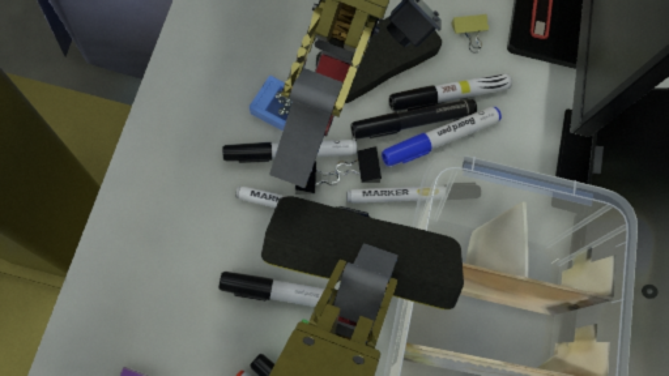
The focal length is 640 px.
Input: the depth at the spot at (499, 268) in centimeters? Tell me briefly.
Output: Close to 55.8 cm.
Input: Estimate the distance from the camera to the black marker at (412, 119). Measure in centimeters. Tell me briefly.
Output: 65.2 cm.
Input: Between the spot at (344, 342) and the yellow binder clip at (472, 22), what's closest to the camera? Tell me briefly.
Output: Should be the spot at (344, 342).
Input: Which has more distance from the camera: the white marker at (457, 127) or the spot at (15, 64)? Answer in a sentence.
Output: The spot at (15, 64) is more distant.
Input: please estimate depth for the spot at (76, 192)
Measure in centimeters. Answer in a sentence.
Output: The depth is 89.3 cm.
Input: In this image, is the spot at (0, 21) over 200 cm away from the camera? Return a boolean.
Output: false
